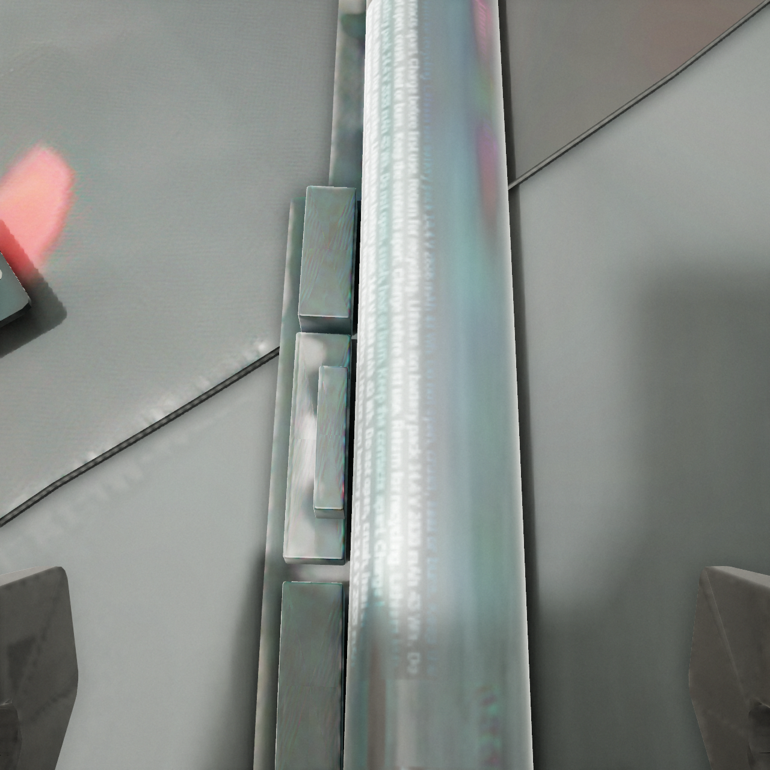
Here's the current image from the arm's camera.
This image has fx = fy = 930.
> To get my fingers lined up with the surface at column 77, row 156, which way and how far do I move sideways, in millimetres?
57 mm left
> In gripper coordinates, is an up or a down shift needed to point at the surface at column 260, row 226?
up
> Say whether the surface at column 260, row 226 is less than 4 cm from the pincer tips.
no
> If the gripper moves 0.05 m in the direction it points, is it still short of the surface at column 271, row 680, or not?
no
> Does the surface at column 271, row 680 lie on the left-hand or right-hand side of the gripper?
left
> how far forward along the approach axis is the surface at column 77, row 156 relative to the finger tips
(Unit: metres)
0.094 m
